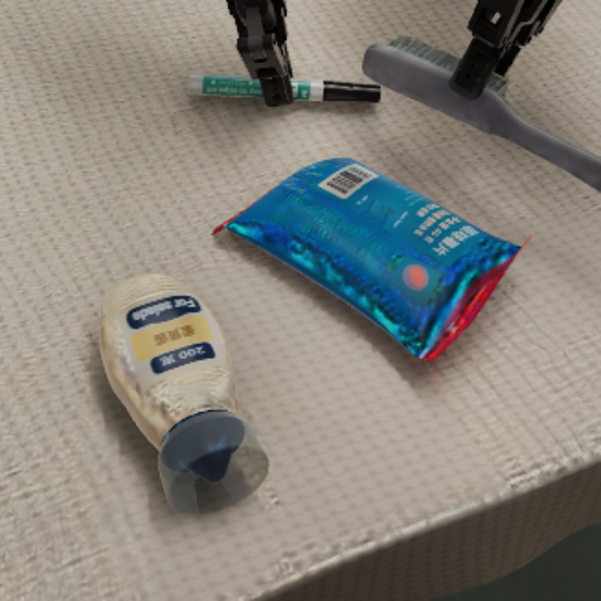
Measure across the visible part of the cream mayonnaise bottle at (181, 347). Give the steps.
Actual span ~ 7.2 cm
Edges: (108, 378), (222, 331)
Apparent span = sqrt((222 - 108)**2 + (378 - 331)**2) = 123 px
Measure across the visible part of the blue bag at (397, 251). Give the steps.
Actual span ~ 15.9 cm
Edges: (282, 182), (484, 303)
Apparent span = sqrt((484 - 282)**2 + (303 - 182)**2) = 235 px
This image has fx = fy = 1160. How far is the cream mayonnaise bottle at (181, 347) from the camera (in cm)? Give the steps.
Depth = focal length * actual span / apparent span = 1160 * 7.2 / 123 = 67.9 cm
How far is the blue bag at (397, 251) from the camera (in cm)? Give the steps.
Depth = focal length * actual span / apparent span = 1160 * 15.9 / 235 = 78.5 cm
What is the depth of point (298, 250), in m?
0.75
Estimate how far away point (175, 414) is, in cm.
63.2
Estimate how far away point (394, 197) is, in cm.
77.5
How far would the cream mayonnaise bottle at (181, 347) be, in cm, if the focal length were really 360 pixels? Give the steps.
Depth = focal length * actual span / apparent span = 360 * 7.2 / 123 = 21.1 cm
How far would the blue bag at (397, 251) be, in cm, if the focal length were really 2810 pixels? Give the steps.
Depth = focal length * actual span / apparent span = 2810 * 15.9 / 235 = 190.1 cm
